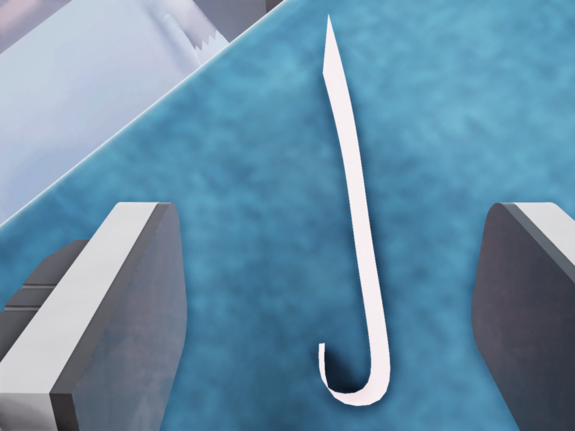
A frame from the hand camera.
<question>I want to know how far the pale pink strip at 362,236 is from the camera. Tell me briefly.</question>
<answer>Looks like 8.9 centimeters.</answer>
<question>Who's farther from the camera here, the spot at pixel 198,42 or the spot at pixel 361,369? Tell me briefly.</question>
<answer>That's the spot at pixel 198,42.</answer>
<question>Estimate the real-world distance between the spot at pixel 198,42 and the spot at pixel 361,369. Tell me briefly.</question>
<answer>About 45.8 centimeters, straight-line.</answer>
